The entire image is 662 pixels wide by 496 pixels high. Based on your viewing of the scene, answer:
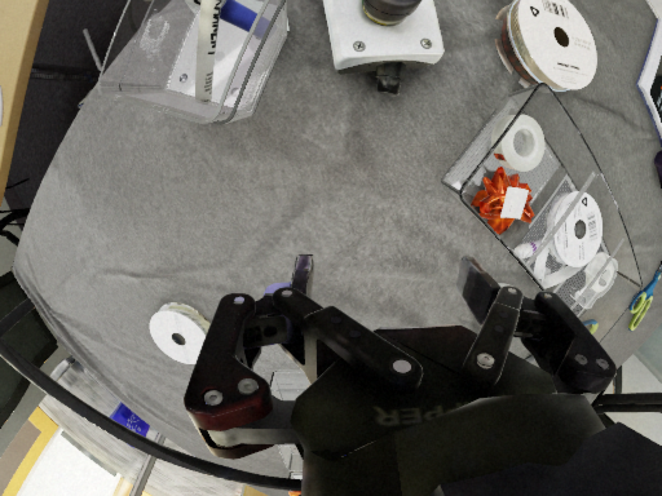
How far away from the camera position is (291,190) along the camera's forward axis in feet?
0.820

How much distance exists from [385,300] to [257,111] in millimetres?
220

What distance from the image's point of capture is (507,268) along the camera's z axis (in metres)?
0.279

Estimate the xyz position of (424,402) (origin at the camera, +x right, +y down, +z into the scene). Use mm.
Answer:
(24, 40, 65)

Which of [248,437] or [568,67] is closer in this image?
[248,437]

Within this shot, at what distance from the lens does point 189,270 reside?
279mm

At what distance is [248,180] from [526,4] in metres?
0.299

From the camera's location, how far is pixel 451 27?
182 mm

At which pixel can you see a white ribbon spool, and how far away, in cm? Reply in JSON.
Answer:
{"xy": [551, 60], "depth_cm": 15.4}

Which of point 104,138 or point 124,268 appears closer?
point 104,138

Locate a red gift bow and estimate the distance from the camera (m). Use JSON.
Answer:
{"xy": [512, 204], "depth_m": 0.221}

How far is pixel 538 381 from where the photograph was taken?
0.214 feet

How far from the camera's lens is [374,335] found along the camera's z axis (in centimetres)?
8.2

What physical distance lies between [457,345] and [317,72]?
22.3 cm

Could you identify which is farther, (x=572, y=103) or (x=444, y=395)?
(x=572, y=103)

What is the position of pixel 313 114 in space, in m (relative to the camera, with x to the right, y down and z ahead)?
(-0.015, -0.114, 0.226)

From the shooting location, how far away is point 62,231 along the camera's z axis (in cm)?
26.6

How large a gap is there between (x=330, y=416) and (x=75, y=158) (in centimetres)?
37.5

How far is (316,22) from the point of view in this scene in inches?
7.46
